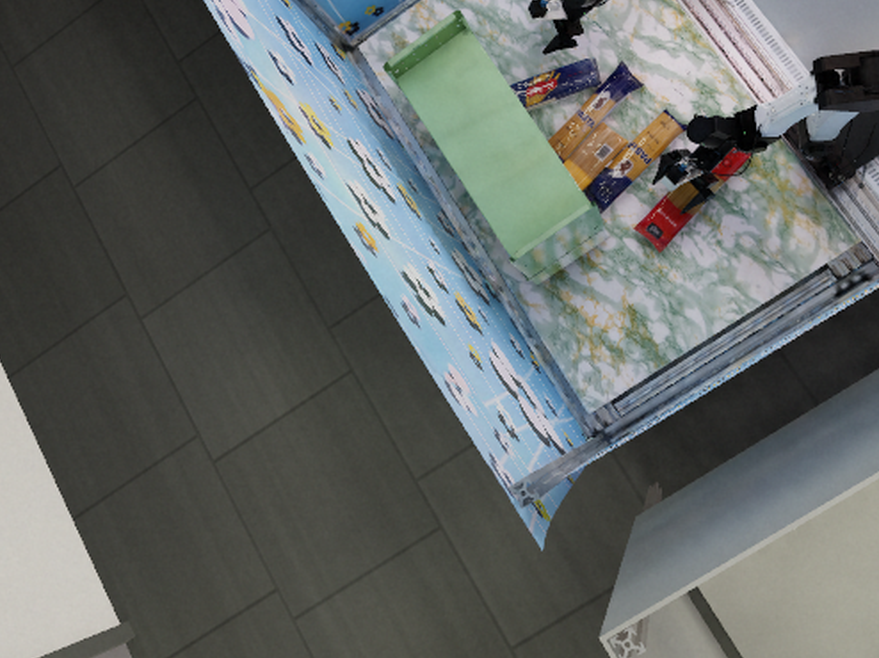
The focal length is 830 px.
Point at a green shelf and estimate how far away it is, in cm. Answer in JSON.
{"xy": [458, 66], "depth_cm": 177.2}
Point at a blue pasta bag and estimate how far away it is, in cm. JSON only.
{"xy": [532, 93], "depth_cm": 197.5}
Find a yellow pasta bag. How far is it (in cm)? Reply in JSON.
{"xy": [595, 153], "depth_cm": 193.0}
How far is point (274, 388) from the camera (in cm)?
288.8
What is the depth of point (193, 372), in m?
2.965
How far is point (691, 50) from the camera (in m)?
1.947
